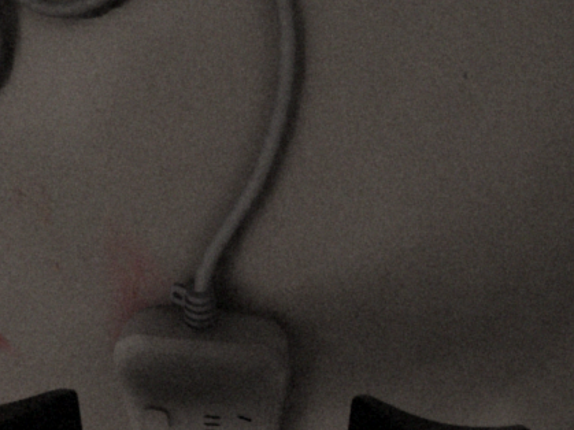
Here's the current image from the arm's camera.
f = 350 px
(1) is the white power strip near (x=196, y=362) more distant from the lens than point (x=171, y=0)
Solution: yep
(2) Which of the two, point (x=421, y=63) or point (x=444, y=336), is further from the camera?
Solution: point (x=444, y=336)
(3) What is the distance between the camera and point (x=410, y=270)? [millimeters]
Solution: 146 mm
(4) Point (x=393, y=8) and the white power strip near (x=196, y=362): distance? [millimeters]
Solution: 148 mm
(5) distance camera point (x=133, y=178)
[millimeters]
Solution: 121 mm
